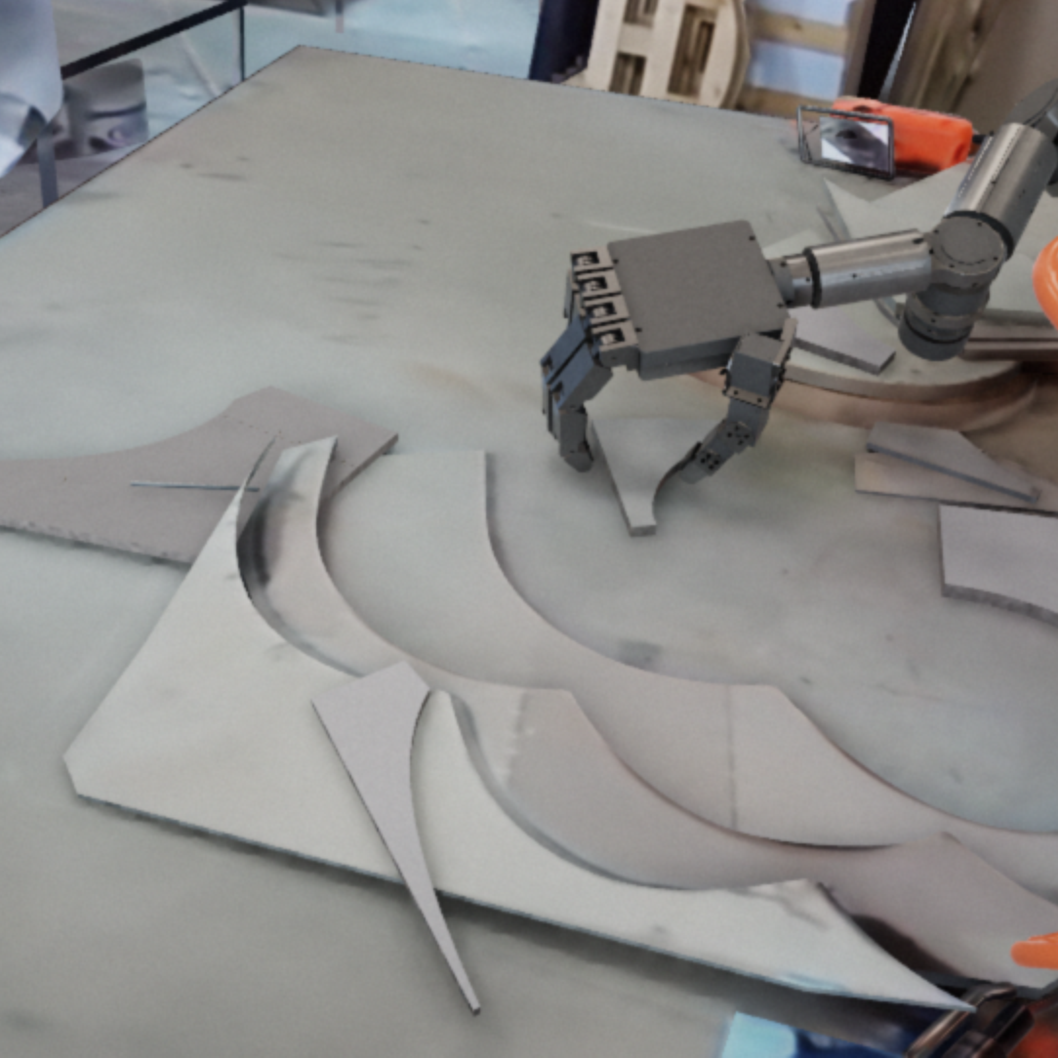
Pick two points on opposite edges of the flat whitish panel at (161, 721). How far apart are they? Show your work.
Actual span ≈ 16.3 cm
Edge pixels: (62, 757), (324, 665)
Span in pixels = sqrt((324 - 62)^2 + (757 - 665)^2) = 278 px
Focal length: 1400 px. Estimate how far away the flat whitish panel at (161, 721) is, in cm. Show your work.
Depth = focal length * actual span / span in pixels = 1400 * 16.3 / 278 = 82.1 cm
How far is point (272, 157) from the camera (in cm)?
177.4
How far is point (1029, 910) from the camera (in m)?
0.766
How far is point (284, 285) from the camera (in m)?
1.441
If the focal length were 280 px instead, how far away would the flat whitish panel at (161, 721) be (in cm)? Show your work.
Depth = focal length * actual span / span in pixels = 280 * 16.3 / 278 = 16.4 cm
